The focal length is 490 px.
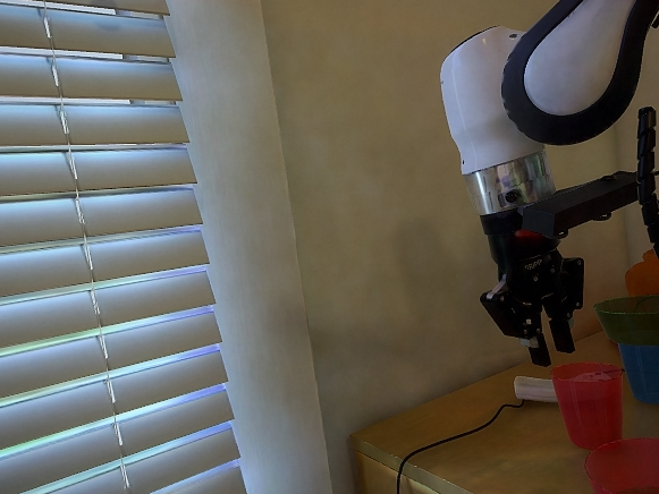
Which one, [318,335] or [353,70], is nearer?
[318,335]

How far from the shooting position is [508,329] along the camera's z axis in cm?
51.9

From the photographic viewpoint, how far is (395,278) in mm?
780

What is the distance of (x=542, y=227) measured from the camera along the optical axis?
43.0 cm

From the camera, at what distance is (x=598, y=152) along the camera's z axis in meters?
1.12

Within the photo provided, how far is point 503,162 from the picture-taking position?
486 mm

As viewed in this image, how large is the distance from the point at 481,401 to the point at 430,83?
536mm

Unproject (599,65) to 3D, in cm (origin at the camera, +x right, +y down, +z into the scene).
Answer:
(19.9, -13.4, 35.7)

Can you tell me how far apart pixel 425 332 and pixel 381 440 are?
21.4 centimetres

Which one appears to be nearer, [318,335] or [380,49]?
[318,335]

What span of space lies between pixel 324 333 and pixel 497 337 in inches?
14.87

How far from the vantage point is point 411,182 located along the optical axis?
2.656 ft

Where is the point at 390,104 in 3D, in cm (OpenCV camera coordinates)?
(10.1, -23.1, 79.6)

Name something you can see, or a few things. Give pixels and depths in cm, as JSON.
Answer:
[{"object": "blue cup", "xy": [651, 373], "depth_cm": 62.4}, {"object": "pink cup", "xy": [600, 416], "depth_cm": 52.7}]

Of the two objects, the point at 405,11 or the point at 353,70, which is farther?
the point at 405,11

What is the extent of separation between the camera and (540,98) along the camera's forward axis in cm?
37.9

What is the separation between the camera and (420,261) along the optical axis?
81.0cm

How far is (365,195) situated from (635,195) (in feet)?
1.24
